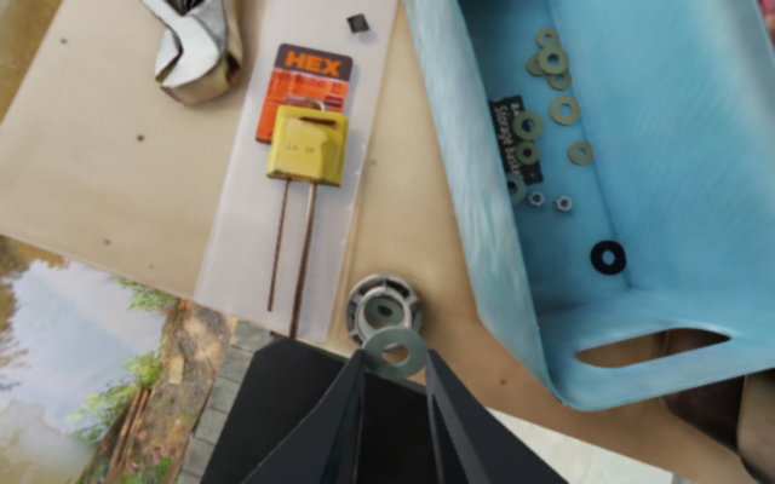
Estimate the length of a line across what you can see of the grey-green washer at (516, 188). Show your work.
True span ≈ 2.1 cm
Edges: (513, 173), (519, 201)
Span in the image = √((519 - 513)² + (201 - 173)²) = 29 px
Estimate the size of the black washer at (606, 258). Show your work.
True span ≈ 2.5 cm
Edges: (590, 258), (626, 258)
Span in the image = 626 - 590 = 36 px
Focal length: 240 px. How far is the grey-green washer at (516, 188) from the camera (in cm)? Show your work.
Distance from the camera = focal length · true span / span in the image = 240 · 2.1 / 29 = 17.4 cm
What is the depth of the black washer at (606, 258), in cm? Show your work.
Distance from the camera = focal length · true span / span in the image = 240 · 2.5 / 36 = 16.7 cm
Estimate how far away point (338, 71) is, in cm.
17.6
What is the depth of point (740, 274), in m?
0.117
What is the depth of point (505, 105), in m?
0.176
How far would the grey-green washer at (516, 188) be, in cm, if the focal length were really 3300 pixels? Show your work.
Distance from the camera = focal length · true span / span in the image = 3300 · 2.1 / 29 = 239.0 cm
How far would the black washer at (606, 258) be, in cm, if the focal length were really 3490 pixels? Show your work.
Distance from the camera = focal length · true span / span in the image = 3490 · 2.5 / 36 = 242.4 cm
